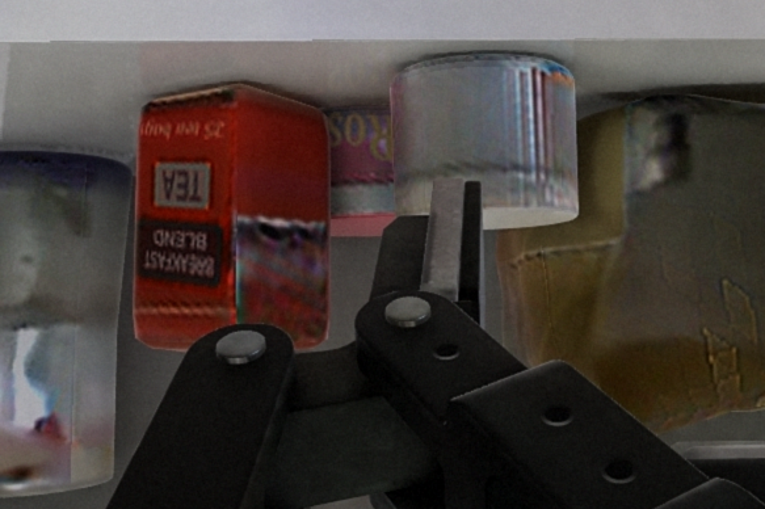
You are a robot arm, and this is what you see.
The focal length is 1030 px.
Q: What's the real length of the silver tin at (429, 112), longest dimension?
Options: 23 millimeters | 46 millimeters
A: 46 millimeters
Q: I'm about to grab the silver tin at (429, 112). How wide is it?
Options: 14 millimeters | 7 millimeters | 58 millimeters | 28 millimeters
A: 28 millimeters
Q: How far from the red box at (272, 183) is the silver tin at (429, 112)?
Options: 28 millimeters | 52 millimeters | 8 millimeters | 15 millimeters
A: 52 millimeters
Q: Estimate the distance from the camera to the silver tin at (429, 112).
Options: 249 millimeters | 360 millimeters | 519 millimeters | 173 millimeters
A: 249 millimeters
